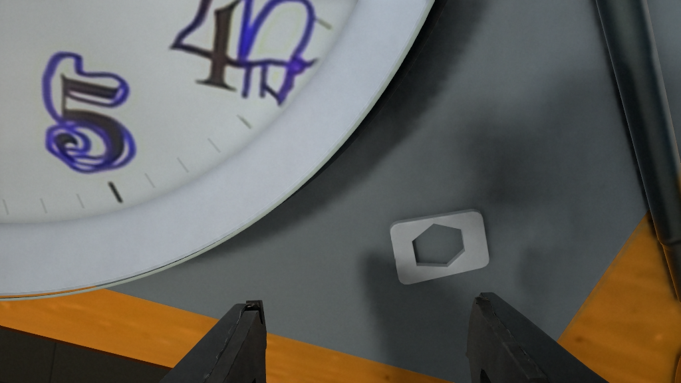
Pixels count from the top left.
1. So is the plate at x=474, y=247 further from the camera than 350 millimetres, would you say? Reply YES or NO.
NO.
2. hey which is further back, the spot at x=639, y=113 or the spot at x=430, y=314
spot at x=430, y=314
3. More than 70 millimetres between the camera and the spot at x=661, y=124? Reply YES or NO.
YES.
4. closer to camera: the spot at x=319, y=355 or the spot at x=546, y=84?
spot at x=546, y=84
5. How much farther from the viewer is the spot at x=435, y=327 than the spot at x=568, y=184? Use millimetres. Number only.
25
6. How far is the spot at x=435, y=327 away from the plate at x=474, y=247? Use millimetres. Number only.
38
